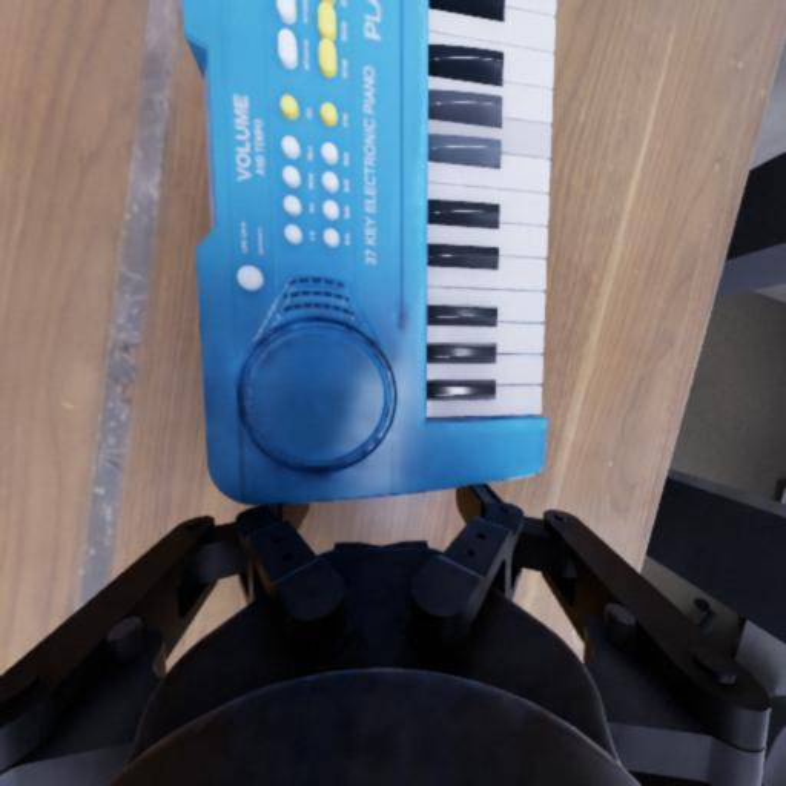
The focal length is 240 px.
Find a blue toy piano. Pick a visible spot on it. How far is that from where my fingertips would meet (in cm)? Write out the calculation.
Where the fingertips would meet: pixel (383, 486), depth: about 14.8 cm
Blue toy piano: pixel (364, 350), depth: about 10.8 cm
Ahead = object depth - fingertip depth = 10.8 - 14.8 = -4.0 cm
Right of the fingertips: about -0.7 cm
Down from the fingertips: about -7.4 cm
Straight-line distance = sqrt(ahead^2 + right^2 + down^2) = sqrt((-4.0)^2 + (-0.7)^2 + (-7.4)^2) = 8.4 cm
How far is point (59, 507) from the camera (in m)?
0.173
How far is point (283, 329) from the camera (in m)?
0.103
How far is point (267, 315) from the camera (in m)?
0.100
